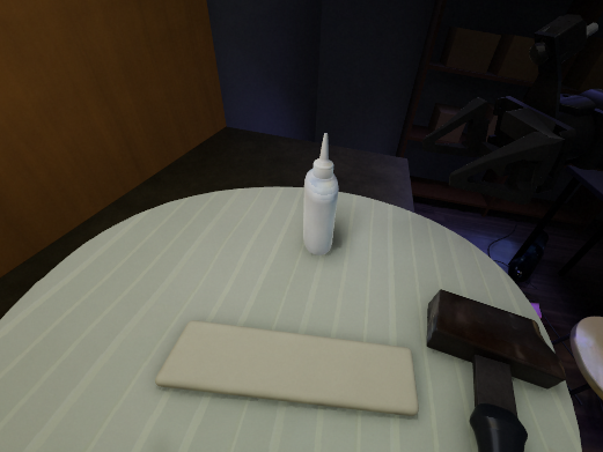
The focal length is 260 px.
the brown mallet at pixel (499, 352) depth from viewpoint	15.2 cm.
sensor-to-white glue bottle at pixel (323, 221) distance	21.9 cm.
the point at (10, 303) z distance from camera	37.2 cm.
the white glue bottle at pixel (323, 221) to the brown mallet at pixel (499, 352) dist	15.6 cm.
